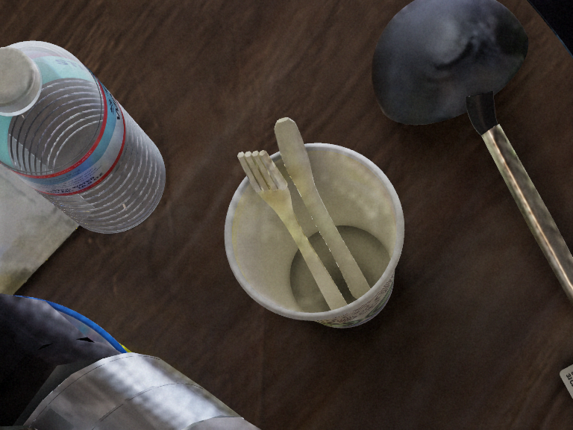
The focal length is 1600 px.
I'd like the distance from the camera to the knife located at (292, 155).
77.8 centimetres

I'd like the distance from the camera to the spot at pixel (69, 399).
52.5 centimetres

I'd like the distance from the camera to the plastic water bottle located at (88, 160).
78.4 centimetres

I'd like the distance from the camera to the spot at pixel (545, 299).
86.3 centimetres

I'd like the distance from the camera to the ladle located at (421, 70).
83.2 centimetres

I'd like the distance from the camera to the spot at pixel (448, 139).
89.3 centimetres

